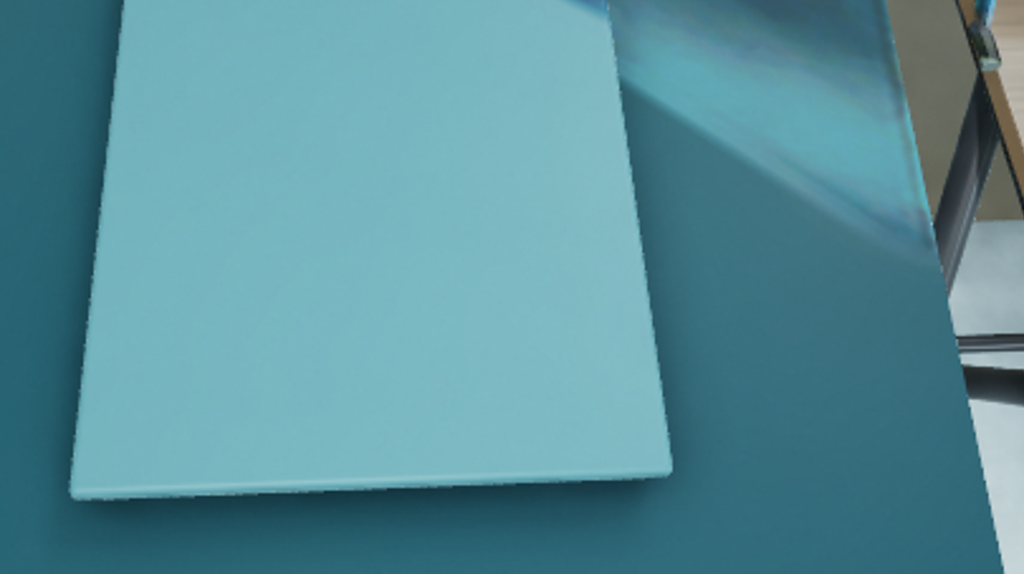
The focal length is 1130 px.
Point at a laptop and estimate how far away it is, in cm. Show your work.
Location: (284, 266)
Edges: (103, 186), (631, 170)
Size in pixels = sqrt((631 - 103)^2 + (186 - 170)^2) = 528 px
Actual size ≈ 23.9 cm
Depth = focal length * actual size / size in pixels = 1130 * 23.9 / 528 = 51.1 cm
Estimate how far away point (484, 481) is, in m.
0.452
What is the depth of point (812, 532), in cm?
47.0
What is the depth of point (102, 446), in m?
0.450
